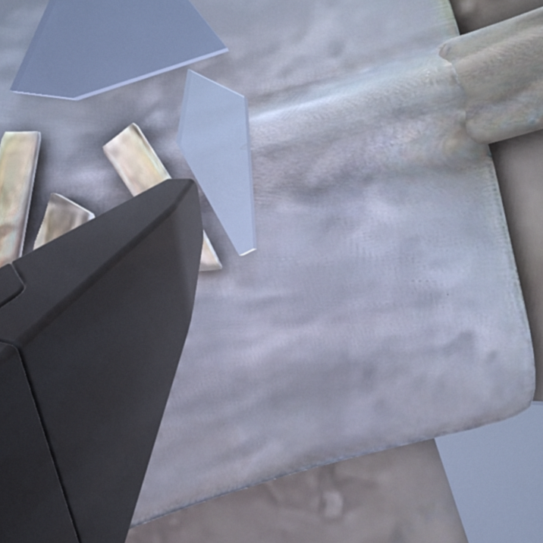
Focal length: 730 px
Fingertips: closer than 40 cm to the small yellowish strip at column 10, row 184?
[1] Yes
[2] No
[1] Yes

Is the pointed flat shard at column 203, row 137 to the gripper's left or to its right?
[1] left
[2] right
[1] left

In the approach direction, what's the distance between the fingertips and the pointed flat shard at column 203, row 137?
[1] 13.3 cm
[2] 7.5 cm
[1] 13.3 cm

